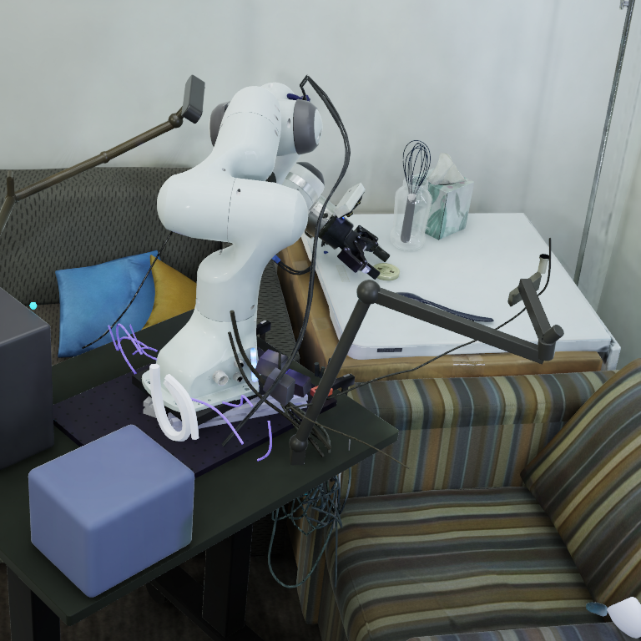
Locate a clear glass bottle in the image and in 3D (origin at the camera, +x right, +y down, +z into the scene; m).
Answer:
(411, 214), at (0.218, -0.251, 2.860)

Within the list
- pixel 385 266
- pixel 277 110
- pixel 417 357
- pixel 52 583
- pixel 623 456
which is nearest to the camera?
pixel 52 583

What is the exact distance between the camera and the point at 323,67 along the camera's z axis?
3.056 metres

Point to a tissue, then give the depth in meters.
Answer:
[443,174], 2.944 meters

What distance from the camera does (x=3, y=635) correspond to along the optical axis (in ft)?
8.753

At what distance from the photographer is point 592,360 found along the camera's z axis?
2652mm

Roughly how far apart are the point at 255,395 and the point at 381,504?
46.0 centimetres

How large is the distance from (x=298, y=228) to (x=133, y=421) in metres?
0.463

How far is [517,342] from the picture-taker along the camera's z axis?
6.257 ft

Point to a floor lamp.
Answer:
[582,250]

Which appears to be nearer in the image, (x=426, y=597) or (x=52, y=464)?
(x=52, y=464)

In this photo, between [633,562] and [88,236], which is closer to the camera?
[633,562]

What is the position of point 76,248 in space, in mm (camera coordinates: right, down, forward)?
(-597, -176, 2934)

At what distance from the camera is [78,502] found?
1.742 metres

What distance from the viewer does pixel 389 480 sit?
100.01 inches

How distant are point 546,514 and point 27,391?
1.132 metres

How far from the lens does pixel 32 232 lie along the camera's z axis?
2894 mm

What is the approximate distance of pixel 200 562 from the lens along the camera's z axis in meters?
2.916

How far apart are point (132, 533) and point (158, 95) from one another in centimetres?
152.4

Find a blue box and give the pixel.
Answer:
[87, 520]

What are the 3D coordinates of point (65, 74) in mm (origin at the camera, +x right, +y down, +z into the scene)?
(-625, -602, 2942)
